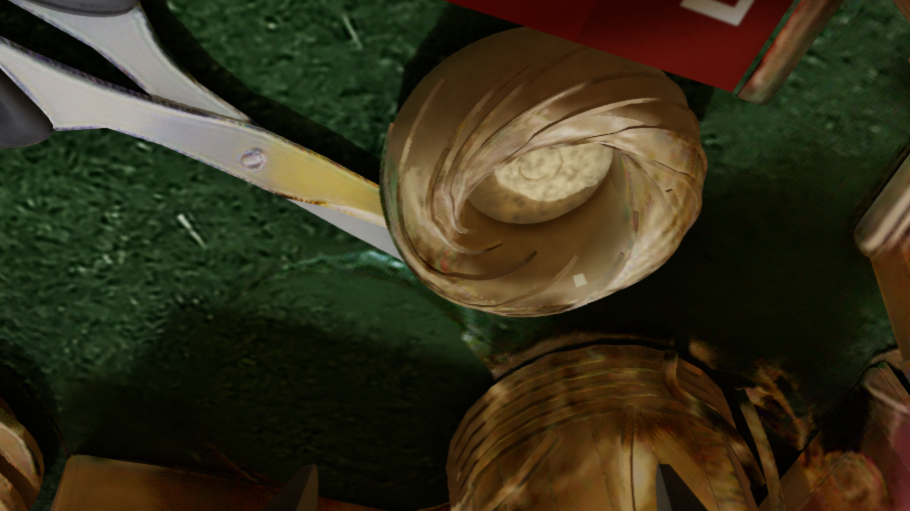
Along the direction of approach, how far does the surface at <659, 234> lie ahead of the tips? Use a full sentence.
Depth-wise, along the approach, the surface at <659, 234> lies in front of the fingers by 6cm.
Along the direction of approach, how far does the surface at <867, 223> lie ahead of the tips? Use a full sentence.
Depth-wise, along the approach, the surface at <867, 223> lies in front of the fingers by 10cm.
what's the side-to-side gap from the fingers to the surface at <659, 234>
Use a full sentence.
Laterally, the surface at <659, 234> lies away from the gripper tips by 3cm right.
Please state the horizontal and vertical adjustment that aligns the gripper's axis with the surface at <867, 223>. Use a full sentence.
For a straight-on approach to the surface at <867, 223>, shift the end effector 9cm right and 0cm up.
